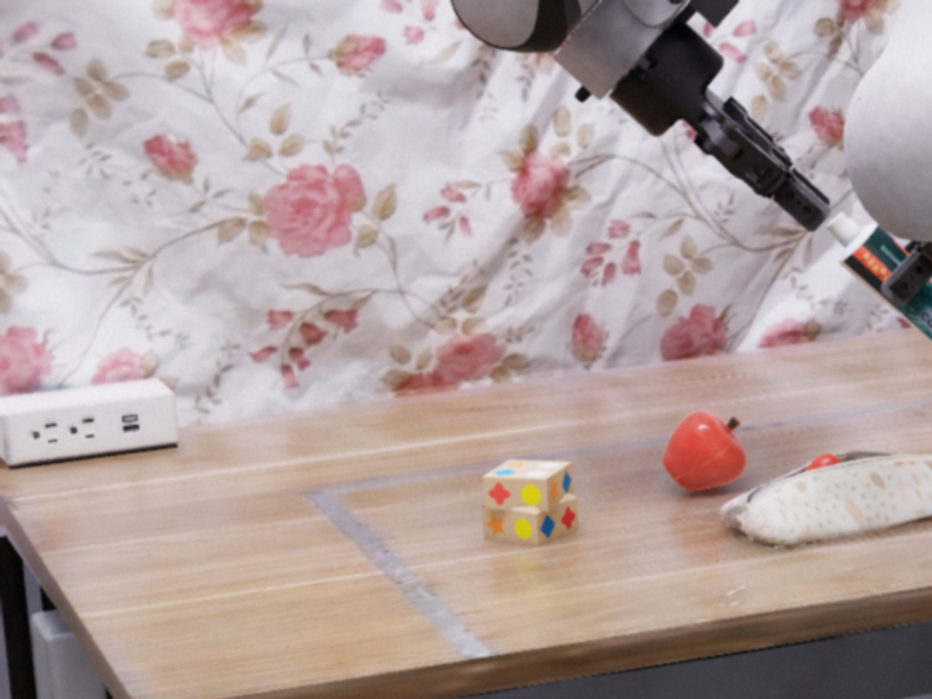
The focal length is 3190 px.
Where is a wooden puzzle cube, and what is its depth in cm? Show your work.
Location: (544, 496)
Endpoints: (484, 503), (576, 503)
Size in pixels = 576 - 484 = 92 px
True size ≈ 6.6 cm
Distance from the camera = focal length · true size / size in pixels = 3190 · 6.6 / 92 = 228.8 cm
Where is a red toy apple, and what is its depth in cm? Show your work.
Location: (696, 456)
Endpoints: (694, 410), (710, 488)
Size in pixels = √((710 - 694)² + (488 - 410)²) = 80 px
True size ≈ 5.9 cm
Distance from the camera = focal length · true size / size in pixels = 3190 · 5.9 / 80 = 235.3 cm
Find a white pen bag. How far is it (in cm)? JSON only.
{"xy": [784, 510], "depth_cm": 219.1}
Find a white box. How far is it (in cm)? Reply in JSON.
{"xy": [152, 426], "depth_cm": 258.4}
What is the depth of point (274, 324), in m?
2.657
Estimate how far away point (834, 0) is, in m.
2.751
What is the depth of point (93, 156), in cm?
257.1
